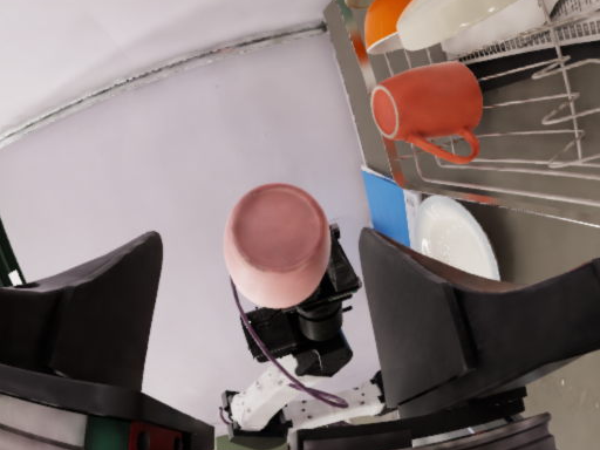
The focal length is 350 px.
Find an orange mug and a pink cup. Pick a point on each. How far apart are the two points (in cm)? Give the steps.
Orange mug: at (421, 118), depth ≈ 30.8 cm
Pink cup: at (291, 261), depth ≈ 18.0 cm
Difference across the image ≈ 18.3 cm
Depth difference = 30.8 − 18.0 = 12.8 cm
Straight-line distance = √(difference across the image² + depth difference²) = √(18.3² + 12.8²) = 22.3 cm
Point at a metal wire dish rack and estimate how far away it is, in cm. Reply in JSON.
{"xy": [599, 177], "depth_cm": 16.8}
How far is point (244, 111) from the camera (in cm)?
78.8
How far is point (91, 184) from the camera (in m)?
0.774
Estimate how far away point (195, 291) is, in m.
0.859
